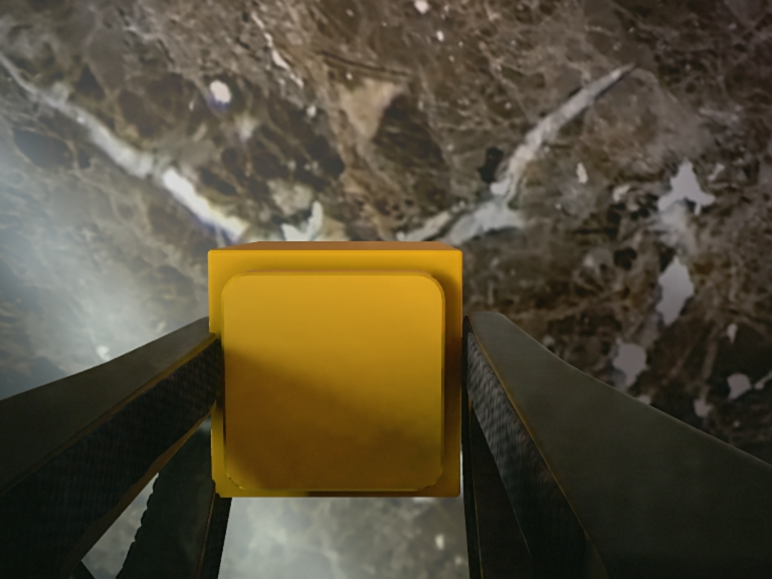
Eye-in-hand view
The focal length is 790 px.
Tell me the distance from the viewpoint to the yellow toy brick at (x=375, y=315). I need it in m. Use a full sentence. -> The depth at the yellow toy brick at (x=375, y=315) is 0.093 m.
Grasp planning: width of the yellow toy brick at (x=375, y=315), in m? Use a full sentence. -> In reality, the yellow toy brick at (x=375, y=315) is 0.029 m wide.
